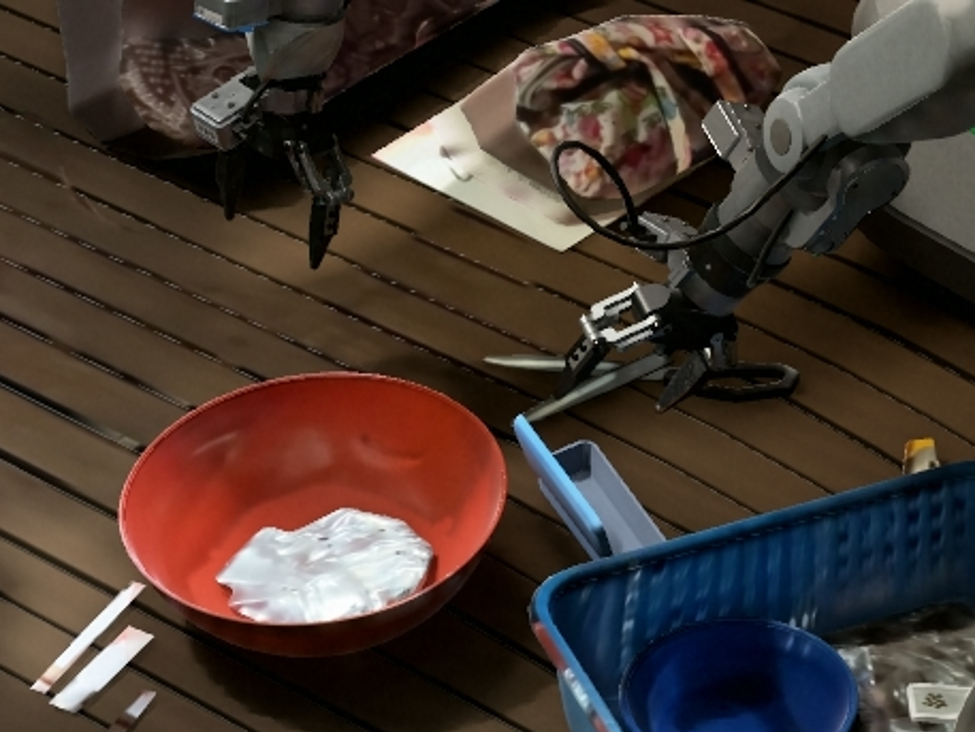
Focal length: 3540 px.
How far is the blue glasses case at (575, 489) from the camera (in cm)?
285.2
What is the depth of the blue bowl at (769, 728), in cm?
250.9
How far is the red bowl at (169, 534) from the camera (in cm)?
268.3
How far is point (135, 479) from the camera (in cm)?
270.0
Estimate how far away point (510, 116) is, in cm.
305.3
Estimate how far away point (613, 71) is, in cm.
303.5
